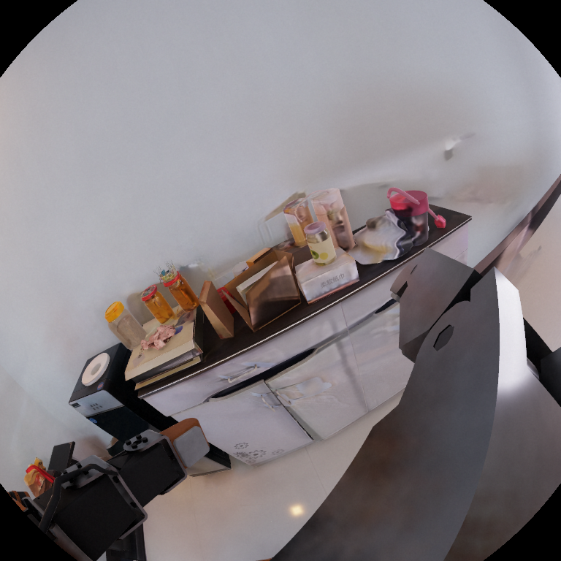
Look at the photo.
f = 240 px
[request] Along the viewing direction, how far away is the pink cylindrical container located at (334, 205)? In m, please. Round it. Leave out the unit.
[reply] 0.72
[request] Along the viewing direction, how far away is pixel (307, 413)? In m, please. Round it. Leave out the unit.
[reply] 0.90
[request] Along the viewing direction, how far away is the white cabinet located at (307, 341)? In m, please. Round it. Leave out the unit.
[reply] 0.73
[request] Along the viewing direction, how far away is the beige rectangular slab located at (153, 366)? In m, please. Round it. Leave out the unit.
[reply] 0.63
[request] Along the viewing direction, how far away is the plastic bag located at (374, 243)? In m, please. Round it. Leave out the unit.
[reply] 0.72
